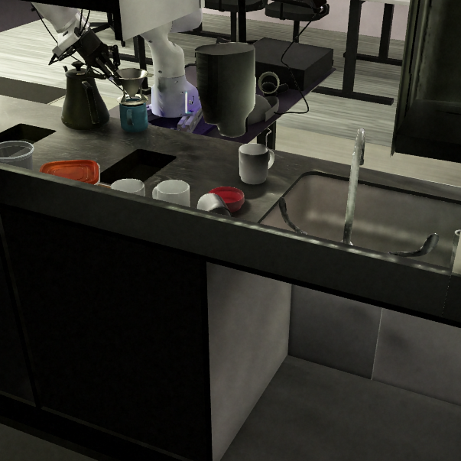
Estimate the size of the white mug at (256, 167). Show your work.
Real size ~ 11.5 cm
Opposite edges: (256, 143), (256, 184)
Size in pixels = 184 - 143 = 41 px
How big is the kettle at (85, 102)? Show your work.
Real size ~ 15.6 cm
Opposite edges: (85, 77), (85, 129)
Size in pixels = 129 - 77 = 52 px
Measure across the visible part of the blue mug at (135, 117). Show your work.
Real size ~ 8.4 cm
Opposite edges: (120, 118), (147, 117)
Size in pixels = sqrt((147 - 120)**2 + (118 - 117)**2) = 27 px
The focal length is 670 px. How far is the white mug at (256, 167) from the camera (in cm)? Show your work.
Depth = focal length * real size / size in pixels = 670 * 11.5 / 41 = 187.9 cm
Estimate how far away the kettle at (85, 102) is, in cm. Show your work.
Depth = focal length * real size / size in pixels = 670 * 15.6 / 52 = 201.0 cm
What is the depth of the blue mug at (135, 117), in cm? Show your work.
Depth = focal length * real size / size in pixels = 670 * 8.4 / 27 = 208.4 cm
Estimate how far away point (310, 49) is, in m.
3.071
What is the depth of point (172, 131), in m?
2.153
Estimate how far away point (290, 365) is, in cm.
238.0
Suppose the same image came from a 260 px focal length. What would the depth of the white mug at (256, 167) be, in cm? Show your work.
Depth = focal length * real size / size in pixels = 260 * 11.5 / 41 = 72.9 cm
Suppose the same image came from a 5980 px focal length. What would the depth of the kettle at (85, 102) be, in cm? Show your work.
Depth = focal length * real size / size in pixels = 5980 * 15.6 / 52 = 1794.0 cm
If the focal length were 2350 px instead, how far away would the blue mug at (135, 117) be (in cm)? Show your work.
Depth = focal length * real size / size in pixels = 2350 * 8.4 / 27 = 731.1 cm
